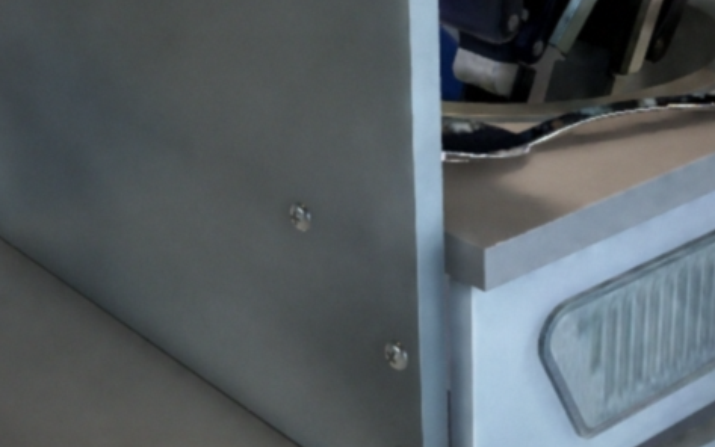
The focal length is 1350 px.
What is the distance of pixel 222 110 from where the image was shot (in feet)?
1.237

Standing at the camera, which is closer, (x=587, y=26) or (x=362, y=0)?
(x=362, y=0)

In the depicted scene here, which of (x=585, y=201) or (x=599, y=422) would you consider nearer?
(x=585, y=201)

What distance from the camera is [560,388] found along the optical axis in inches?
14.12

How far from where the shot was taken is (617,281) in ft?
1.183

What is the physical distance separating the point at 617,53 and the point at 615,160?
0.105 metres

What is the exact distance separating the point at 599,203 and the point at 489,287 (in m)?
0.040

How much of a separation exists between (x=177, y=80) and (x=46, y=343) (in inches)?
4.81

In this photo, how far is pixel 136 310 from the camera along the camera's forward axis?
0.463m

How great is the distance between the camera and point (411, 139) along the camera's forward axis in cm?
31.3

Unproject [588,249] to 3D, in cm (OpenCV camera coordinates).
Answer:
(6.0, 0.7, 35.2)

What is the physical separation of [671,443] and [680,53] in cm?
16.1

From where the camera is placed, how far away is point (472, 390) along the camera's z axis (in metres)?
0.339

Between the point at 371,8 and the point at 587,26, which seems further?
the point at 587,26

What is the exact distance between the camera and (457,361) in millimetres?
341

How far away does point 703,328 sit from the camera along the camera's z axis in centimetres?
39.7

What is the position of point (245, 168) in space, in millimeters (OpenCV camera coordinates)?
(-31, -15, 376)
